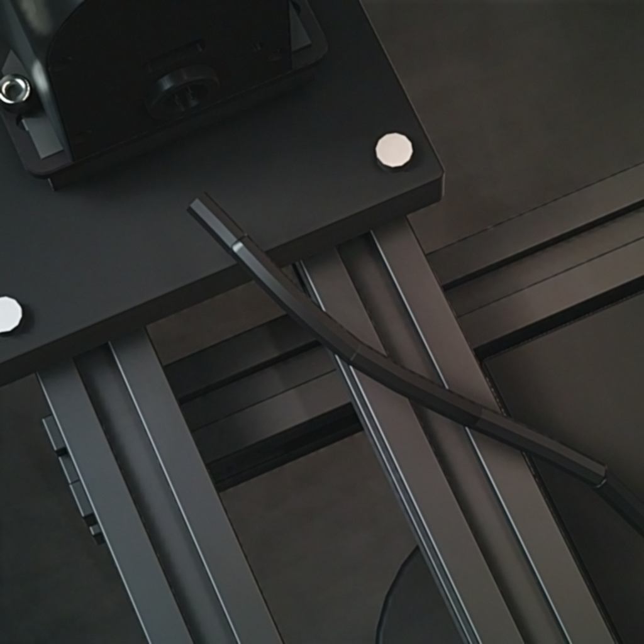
The surface at (x=24, y=395) to the surface at (x=219, y=300), how far?

Approx. 13.1 centimeters

The surface at (x=478, y=233) to the surface at (x=338, y=404), how far?

Approx. 6.1 centimeters

The surface at (x=549, y=438) to the surface at (x=183, y=318), how far?

Approx. 83.2 centimeters

The surface at (x=132, y=424) vs the surface at (x=219, y=300): is the first one nearer the camera?

Yes

The surface at (x=24, y=395) and the surface at (x=338, y=404): which is further from the camera?

The surface at (x=24, y=395)

